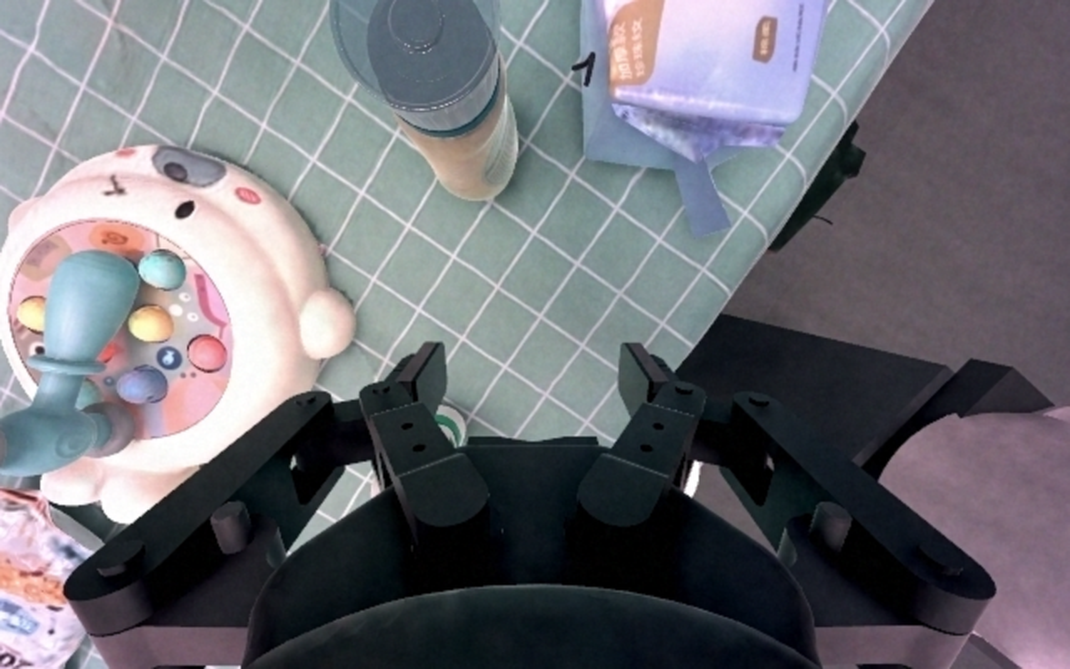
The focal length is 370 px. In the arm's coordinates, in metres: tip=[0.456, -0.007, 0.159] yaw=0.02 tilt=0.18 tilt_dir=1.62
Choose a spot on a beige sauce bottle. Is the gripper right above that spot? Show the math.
Beige sauce bottle: pixel (460, 159)
Going straight down, the gripper lands at: (533, 320)
Error right in the picture ≈ -0.034 m
Error up in the picture ≈ 0.089 m
Picture right, in the arm's axes = (cos(yaw), sin(yaw)) = (cos(0.02), sin(0.02)) = (1.000, 0.020)
Picture up, in the arm's axes = (-sin(yaw), cos(yaw)) = (-0.020, 1.000)
Move = error right × picture right + error up × picture up = -0.034 × (1.000, 0.020) + 0.089 × (-0.020, 1.000) = (-0.036, 0.088) m
Target = tip + move = (0.456, -0.007) + (-0.036, 0.088) = (0.420, 0.081) m
Distance to move = √((-0.036)² + 0.088²) = 0.095 m
Lined up (within 0.02 m)? 0.095 ≥ 0.02, so no
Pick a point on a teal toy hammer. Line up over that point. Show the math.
Teal toy hammer: pixel (54, 432)
Going straight down, the gripper lands at: (533, 320)
Error right in the picture ≈ -0.253 m
Error up in the picture ≈ -0.048 m
Picture right, in the arm's axes = (cos(yaw), sin(yaw)) = (cos(0.02), sin(0.02)) = (1.000, 0.020)
Picture up, in the arm's axes = (-sin(yaw), cos(yaw)) = (-0.020, 1.000)
Move = error right × picture right + error up × picture up = -0.253 × (1.000, 0.020) + (-0.048) × (-0.020, 1.000) = (-0.252, -0.053) m
Target = tip + move = (0.456, -0.007) + (-0.252, -0.053) = (0.204, -0.060) m
Distance to move = √((-0.252)² + (-0.053)²) = 0.258 m
Lined up before the move (within 0.02 m)? 0.258 ≥ 0.02, so no
